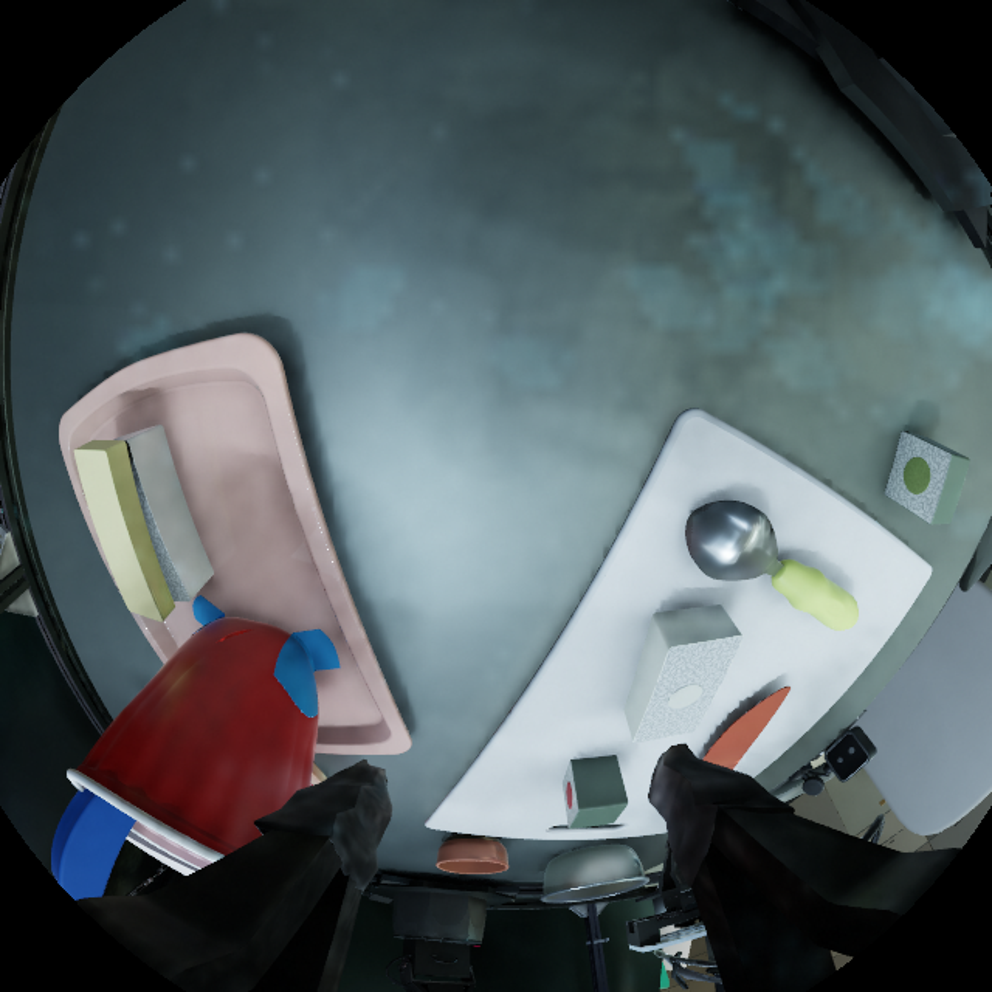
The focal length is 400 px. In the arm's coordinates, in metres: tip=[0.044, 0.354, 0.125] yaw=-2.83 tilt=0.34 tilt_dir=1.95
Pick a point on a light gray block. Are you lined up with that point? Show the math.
Light gray block: at (144, 453)
Going straight down, the gripper lands at: (507, 574)
Gap right in the image: about -0.138 m
Gap up in the image: about 0.059 m
Image right, in the arm's axes = (cos(yaw), sin(yaw)) = (cos(-2.83), sin(-2.83)) = (-0.952, -0.307)
Image up, in the arm's axes = (-sin(yaw), cos(yaw)) = (0.307, -0.952)
Move = gap right * image right + gap up * image up = -0.138 * (-0.952, -0.307) + 0.059 * (0.307, -0.952) = (0.149, -0.014) m
Goal = tip + move = (0.044, 0.354) + (0.149, -0.014) = (0.193, 0.340) m
Length of the move = sqrt(0.149^2 + (-0.014)^2) = 0.150 m
Lined up (within 0.02 m)? 0.150 >= 0.02, so no
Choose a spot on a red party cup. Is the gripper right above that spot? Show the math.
Red party cup: at (230, 741)
Going straight down, the gripper lands at: (507, 574)
Gap right in the image: about -0.092 m
Gap up in the image: about -0.022 m
Image right, in the arm's axes = (cos(yaw), sin(yaw)) = (cos(-2.83), sin(-2.83)) = (-0.952, -0.307)
Image up, in the arm's axes = (-sin(yaw), cos(yaw)) = (0.307, -0.952)
Move = gap right * image right + gap up * image up = -0.092 * (-0.952, -0.307) + (-0.022) * (0.307, -0.952) = (0.081, 0.049) m
Goal = tip + move = (0.044, 0.354) + (0.081, 0.049) = (0.125, 0.403) m
Length of the move = sqrt(0.081^2 + 0.049^2) = 0.095 m
Lined up (within 0.02 m)? 0.095 >= 0.02, so no
